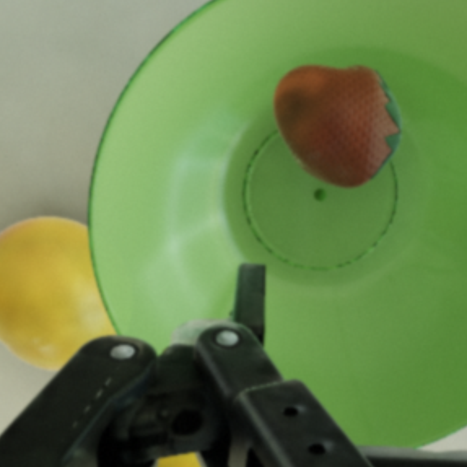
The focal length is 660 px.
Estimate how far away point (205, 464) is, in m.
0.126
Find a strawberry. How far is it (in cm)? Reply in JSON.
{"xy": [349, 135], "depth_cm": 23.2}
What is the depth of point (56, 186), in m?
0.280
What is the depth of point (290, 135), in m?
0.238
